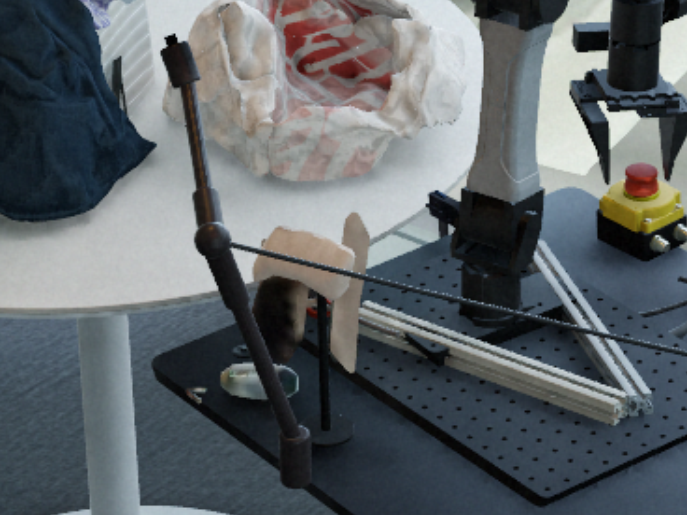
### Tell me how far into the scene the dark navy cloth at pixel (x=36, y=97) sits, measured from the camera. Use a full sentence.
Measured from the camera, the dark navy cloth at pixel (x=36, y=97) is 14ft away.

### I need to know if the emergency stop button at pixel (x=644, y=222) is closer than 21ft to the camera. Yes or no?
yes

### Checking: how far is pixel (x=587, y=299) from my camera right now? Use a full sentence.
The distance between the lens and pixel (x=587, y=299) is 14ft.

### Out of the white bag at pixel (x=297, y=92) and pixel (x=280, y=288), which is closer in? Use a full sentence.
Between the white bag at pixel (x=297, y=92) and pixel (x=280, y=288), the one that comes first in depth is pixel (x=280, y=288).

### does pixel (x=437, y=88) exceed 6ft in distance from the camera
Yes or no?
yes

